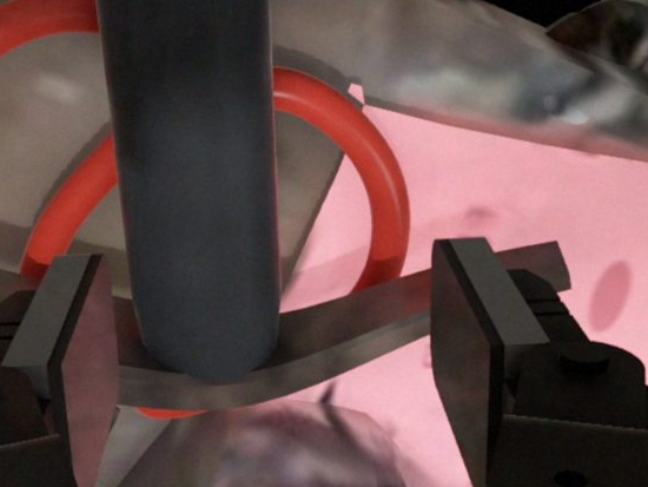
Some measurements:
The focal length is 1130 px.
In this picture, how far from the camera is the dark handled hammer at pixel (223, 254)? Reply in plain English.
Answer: The distance from the camera to the dark handled hammer at pixel (223, 254) is 216 millimetres.
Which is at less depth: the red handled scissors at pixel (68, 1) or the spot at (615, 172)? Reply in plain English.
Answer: The red handled scissors at pixel (68, 1) and the spot at (615, 172) differ in depth, and the closer of them is the red handled scissors at pixel (68, 1).
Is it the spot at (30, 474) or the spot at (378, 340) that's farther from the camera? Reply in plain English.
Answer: Between the spot at (30, 474) and the spot at (378, 340), the object deeper in the scene is the spot at (378, 340).
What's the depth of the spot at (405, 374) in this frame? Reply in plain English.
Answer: The z-distance from the camera to the spot at (405, 374) is 284 millimetres.
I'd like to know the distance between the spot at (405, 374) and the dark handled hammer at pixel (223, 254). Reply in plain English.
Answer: The distance from the spot at (405, 374) to the dark handled hammer at pixel (223, 254) is 84 millimetres.
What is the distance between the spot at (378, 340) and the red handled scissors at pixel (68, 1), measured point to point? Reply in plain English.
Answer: From the spot at (378, 340) to the red handled scissors at pixel (68, 1) it is 92 millimetres.
